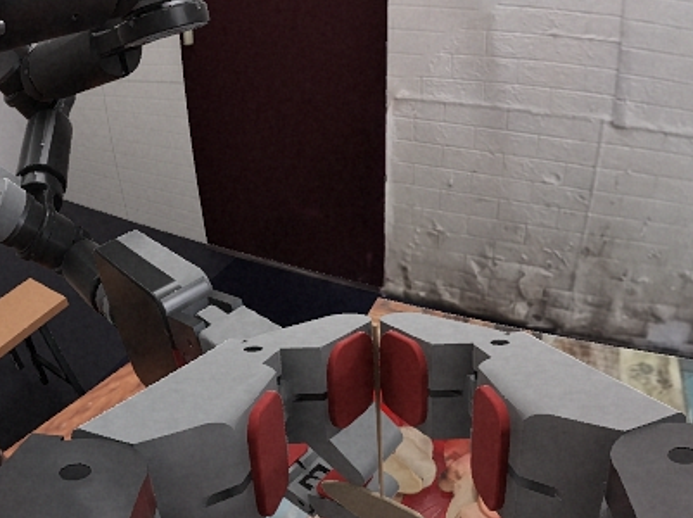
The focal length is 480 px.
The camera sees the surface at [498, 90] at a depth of 4.4 feet.
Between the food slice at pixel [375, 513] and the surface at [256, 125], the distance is 5.6 feet.
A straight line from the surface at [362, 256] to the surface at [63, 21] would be 5.4 feet long.
